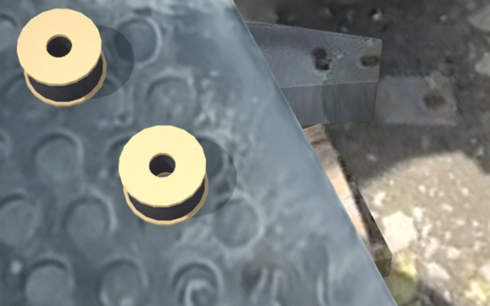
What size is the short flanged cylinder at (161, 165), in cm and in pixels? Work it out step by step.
Physical span ≈ 3.0 cm
Endpoints: (152, 127), (176, 223)
Apparent span = √((176 − 152)² + (223 − 127)²) = 99 px
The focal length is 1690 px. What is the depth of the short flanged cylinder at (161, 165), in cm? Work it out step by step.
Distance = focal length × physical span ÷ apparent span = 1690 × 3.0 ÷ 99 = 51.2 cm
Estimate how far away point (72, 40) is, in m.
0.52
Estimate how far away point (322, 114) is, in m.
1.56
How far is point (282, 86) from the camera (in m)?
1.51
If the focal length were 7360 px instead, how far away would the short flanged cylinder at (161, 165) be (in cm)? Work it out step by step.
Distance = focal length × physical span ÷ apparent span = 7360 × 3.0 ÷ 99 = 223.0 cm
